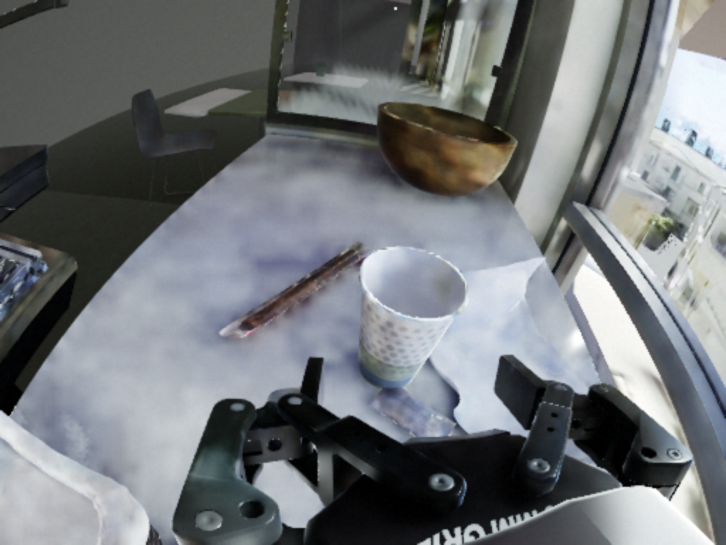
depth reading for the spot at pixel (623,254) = 0.498 metres
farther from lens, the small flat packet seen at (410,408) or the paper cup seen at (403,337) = The small flat packet
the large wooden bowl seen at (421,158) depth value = 0.579 metres
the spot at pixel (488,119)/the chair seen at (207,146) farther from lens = The chair seen at (207,146)
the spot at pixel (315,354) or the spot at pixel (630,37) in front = The spot at pixel (315,354)
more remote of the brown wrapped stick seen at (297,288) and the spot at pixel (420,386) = The brown wrapped stick seen at (297,288)
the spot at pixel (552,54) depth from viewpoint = 0.542 metres
